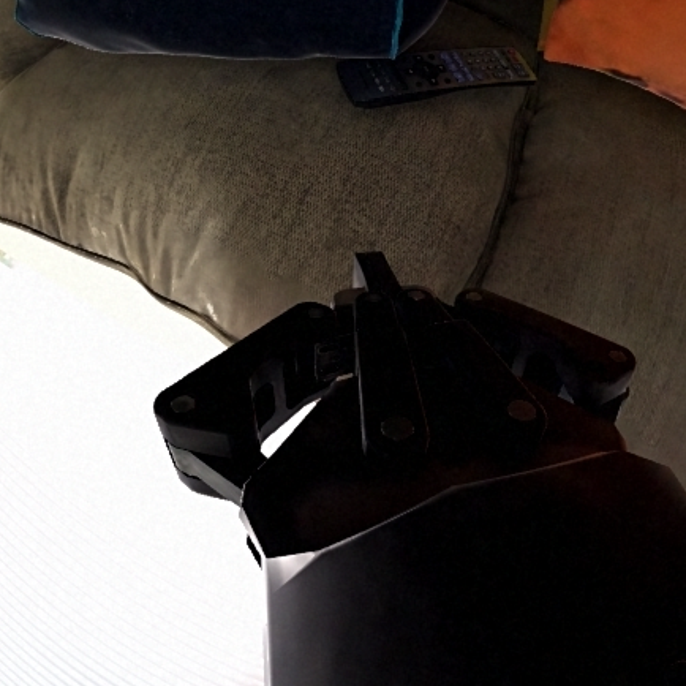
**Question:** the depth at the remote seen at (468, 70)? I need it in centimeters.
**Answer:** 30.5 cm

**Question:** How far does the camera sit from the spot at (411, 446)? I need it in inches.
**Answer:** 2.8 in

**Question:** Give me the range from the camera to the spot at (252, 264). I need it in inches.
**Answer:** 13.1 in

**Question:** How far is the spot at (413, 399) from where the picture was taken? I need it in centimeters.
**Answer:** 8.1 cm

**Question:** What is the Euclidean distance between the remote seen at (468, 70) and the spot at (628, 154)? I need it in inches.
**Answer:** 6.9 in

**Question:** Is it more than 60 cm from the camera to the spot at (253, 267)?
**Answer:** no

